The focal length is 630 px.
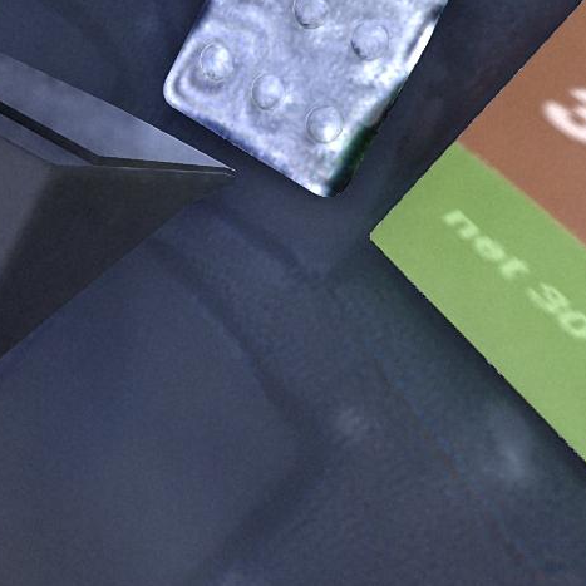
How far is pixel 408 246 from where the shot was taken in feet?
0.38

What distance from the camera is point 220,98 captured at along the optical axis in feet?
0.45

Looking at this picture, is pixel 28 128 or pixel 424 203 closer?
pixel 28 128

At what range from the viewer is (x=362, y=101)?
0.403 feet

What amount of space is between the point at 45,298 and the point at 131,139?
0.086 ft

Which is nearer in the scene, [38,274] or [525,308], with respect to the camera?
[38,274]

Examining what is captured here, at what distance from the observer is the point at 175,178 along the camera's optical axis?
81 mm

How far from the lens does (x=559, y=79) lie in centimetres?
10.7

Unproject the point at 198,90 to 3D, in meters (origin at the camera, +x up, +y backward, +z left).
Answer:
(0.046, -0.138, 0.021)

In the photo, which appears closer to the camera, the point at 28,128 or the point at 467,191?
the point at 28,128

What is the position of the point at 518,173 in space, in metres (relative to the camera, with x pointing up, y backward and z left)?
(0.021, -0.109, -0.040)

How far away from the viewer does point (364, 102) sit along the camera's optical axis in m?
0.12

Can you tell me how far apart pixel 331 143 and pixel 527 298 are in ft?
0.16

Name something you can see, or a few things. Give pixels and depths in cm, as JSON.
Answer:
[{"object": "bent blister pack", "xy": [351, 29], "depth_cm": 12.3}]

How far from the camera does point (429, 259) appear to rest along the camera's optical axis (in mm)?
115

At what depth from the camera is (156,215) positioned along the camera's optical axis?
82 millimetres

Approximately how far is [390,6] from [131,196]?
0.257 feet

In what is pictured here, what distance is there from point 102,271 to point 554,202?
2.95 inches
